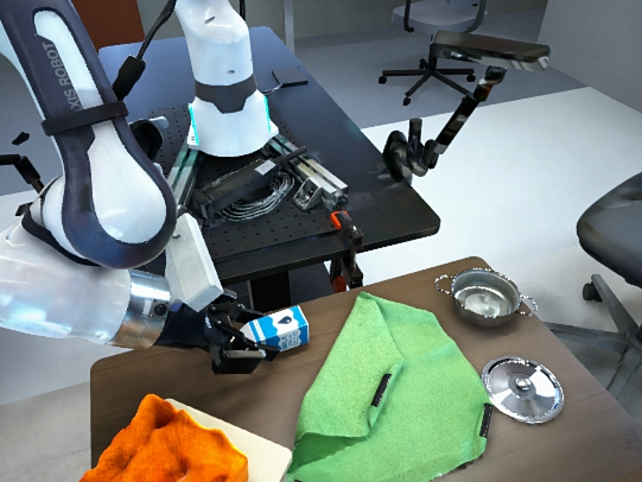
how much farther the long black box at pixel x=259, y=176 is than the silver lid at pixel x=504, y=378: 22 cm.
camera-to-green cloth at pixel x=414, y=387 distance: 63 cm.
closest to lens, the silver pot at pixel x=497, y=302 or the spot at x=110, y=272: The spot at x=110, y=272.
the spot at x=585, y=378 distance from lens: 65 cm.
